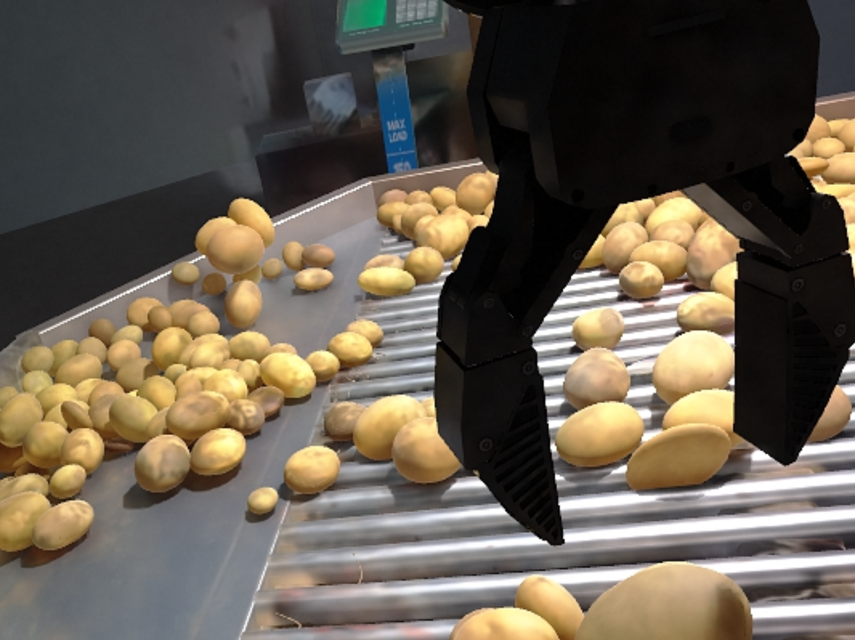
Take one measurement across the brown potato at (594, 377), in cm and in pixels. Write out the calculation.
Physical size ≈ 4.4 cm
Opposite edges: (563, 383), (627, 371)
Size in the image = √((627 − 563)² + (383 − 371)²) = 65 px
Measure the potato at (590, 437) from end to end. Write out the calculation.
Physical size ≈ 5.9 cm
Opposite edges: (556, 449), (642, 420)
Size in the image = √((642 − 556)² + (449 − 420)²) = 91 px
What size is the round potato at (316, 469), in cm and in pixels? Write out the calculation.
Physical size ≈ 3.8 cm
Opposite edges: (283, 469), (340, 469)
Size in the image = 340 − 283 = 57 px
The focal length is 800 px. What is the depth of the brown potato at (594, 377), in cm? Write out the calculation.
Distance = focal length × physical size / size in the image = 800 × 4.4 / 65 = 54.2 cm
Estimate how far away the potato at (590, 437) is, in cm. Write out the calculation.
Distance = focal length × physical size / size in the image = 800 × 5.9 / 91 = 51.9 cm
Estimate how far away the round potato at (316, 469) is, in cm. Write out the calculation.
Distance = focal length × physical size / size in the image = 800 × 3.8 / 57 = 53.3 cm
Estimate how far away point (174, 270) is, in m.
0.997
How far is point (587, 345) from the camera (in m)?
0.638
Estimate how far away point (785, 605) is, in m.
0.372
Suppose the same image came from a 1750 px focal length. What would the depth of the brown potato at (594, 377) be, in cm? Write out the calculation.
Distance = focal length × physical size / size in the image = 1750 × 4.4 / 65 = 118.5 cm
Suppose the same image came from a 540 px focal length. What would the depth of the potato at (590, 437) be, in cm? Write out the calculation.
Distance = focal length × physical size / size in the image = 540 × 5.9 / 91 = 35.0 cm
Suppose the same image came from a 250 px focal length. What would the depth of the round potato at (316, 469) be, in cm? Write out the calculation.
Distance = focal length × physical size / size in the image = 250 × 3.8 / 57 = 16.7 cm
